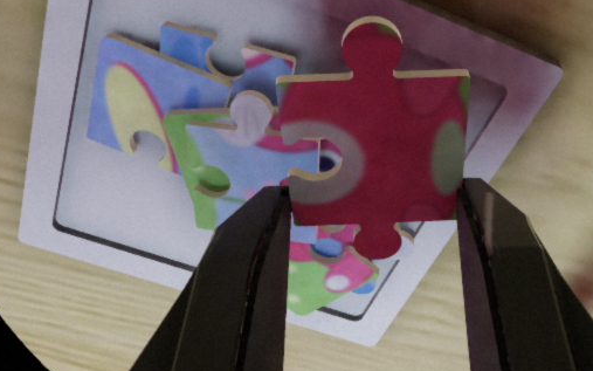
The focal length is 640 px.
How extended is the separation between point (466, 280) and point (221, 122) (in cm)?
6.9

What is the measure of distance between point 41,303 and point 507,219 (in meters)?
0.171

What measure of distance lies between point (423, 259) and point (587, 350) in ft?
0.322

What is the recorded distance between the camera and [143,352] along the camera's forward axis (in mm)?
87

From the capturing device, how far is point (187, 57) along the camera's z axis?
0.145m

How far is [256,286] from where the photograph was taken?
0.281 ft

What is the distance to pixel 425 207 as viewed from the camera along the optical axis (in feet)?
0.370

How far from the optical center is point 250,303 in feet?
0.275

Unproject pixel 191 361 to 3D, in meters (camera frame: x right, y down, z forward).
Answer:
(-0.012, 0.020, 0.078)

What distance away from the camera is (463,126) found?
10.1 cm

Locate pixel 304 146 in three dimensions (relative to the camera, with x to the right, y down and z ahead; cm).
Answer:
(0.2, -0.9, 14.2)

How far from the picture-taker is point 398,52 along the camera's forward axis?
0.093 metres

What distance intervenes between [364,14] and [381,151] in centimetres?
4.1

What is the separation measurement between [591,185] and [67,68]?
5.16 inches

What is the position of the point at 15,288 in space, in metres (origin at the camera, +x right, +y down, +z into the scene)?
(-0.086, 0.031, 0.215)

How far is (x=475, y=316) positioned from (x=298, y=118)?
0.133 ft

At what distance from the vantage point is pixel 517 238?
8.6 cm

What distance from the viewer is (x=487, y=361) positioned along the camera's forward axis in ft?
0.270
